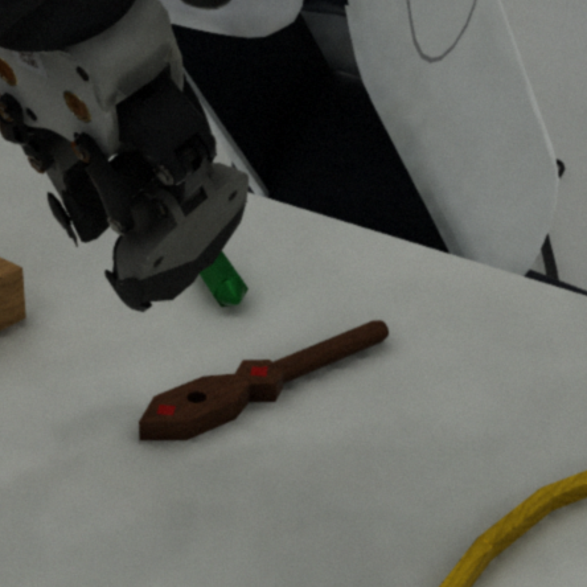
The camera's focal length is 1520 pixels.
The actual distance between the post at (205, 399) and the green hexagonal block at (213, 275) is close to 0.104 metres.
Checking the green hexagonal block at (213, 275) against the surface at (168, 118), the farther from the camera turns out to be the green hexagonal block at (213, 275).
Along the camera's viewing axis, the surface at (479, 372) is 0.697 metres out.
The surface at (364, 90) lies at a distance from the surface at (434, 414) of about 0.659 metres.
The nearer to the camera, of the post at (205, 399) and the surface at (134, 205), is the surface at (134, 205).
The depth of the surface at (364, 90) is 1.285 metres.
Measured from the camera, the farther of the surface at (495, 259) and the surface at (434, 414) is the surface at (495, 259).
